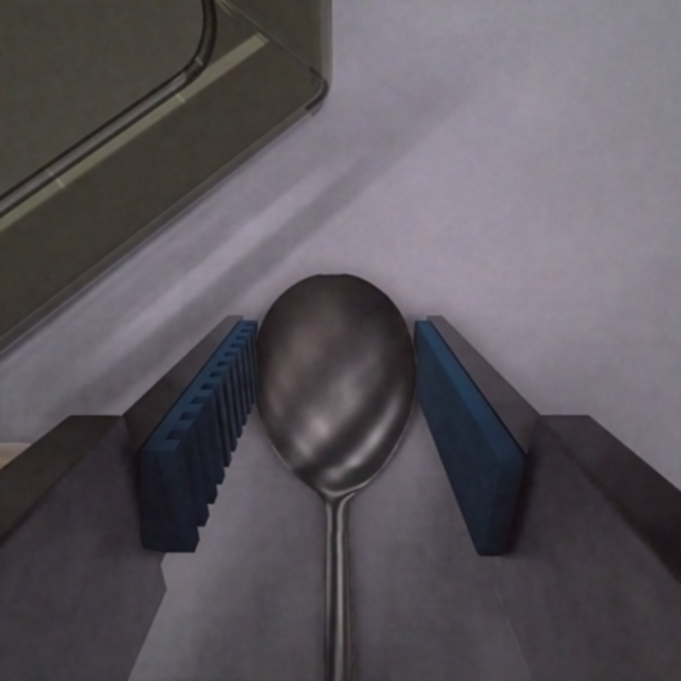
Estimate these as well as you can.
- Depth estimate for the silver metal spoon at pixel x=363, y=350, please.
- 88 millimeters from the camera.
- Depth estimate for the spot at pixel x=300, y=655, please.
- 80 millimeters from the camera.
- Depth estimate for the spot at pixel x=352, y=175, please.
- 109 millimeters from the camera.
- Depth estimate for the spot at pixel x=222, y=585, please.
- 84 millimeters from the camera.
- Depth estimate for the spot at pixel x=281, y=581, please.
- 84 millimeters from the camera.
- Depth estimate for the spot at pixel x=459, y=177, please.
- 109 millimeters from the camera.
